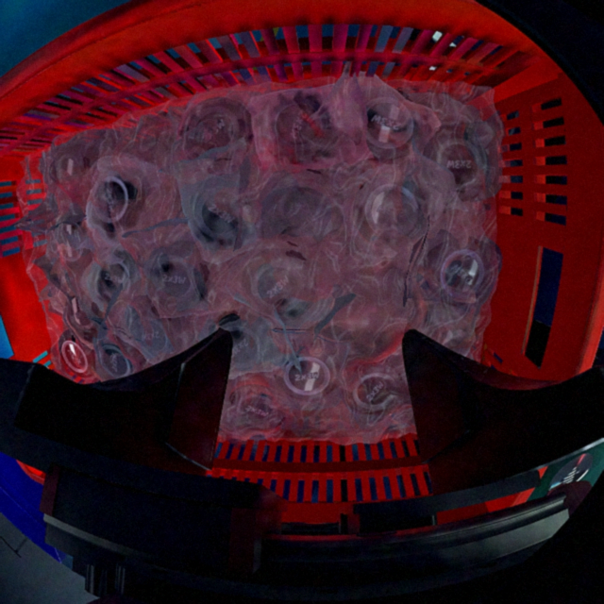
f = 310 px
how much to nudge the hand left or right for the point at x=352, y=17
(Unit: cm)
2.3 to the right

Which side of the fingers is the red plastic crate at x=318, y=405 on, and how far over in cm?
1.1 to the right

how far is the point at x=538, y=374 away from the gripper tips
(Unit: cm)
23.6

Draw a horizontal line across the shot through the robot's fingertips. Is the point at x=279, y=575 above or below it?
Below

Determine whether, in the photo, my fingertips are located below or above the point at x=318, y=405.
Above

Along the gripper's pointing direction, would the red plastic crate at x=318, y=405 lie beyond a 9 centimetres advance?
No

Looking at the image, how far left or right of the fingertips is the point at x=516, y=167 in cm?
20.1 to the right

